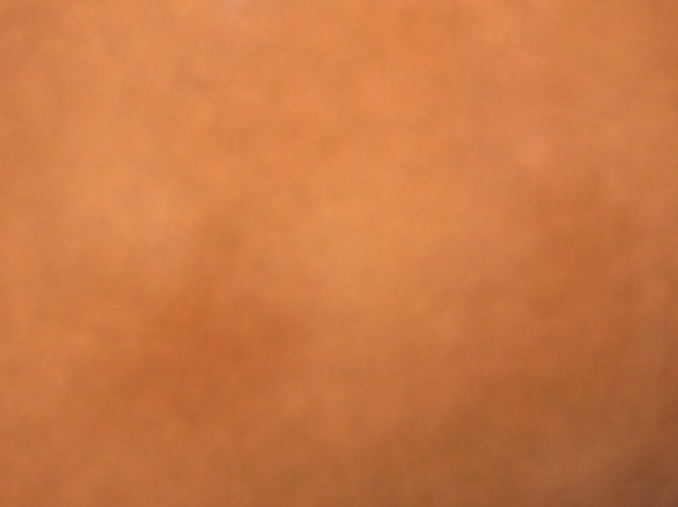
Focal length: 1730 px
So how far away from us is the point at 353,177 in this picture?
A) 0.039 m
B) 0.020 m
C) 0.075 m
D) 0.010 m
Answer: C
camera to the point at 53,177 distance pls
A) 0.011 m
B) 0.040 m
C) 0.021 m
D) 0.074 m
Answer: D
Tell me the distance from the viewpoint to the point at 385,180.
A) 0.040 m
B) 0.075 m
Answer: B
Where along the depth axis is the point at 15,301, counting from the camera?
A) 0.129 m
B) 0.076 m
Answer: B
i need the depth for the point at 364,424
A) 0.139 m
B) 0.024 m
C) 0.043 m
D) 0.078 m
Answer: D
